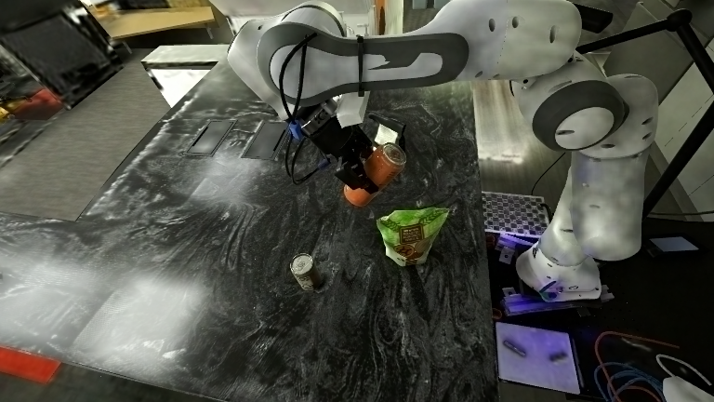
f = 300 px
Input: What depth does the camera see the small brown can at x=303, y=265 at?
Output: 70.7 centimetres
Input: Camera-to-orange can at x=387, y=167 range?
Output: 56.1 centimetres
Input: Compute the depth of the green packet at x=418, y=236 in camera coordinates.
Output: 71.5 centimetres
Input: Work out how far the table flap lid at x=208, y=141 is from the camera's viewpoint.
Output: 120.0 centimetres
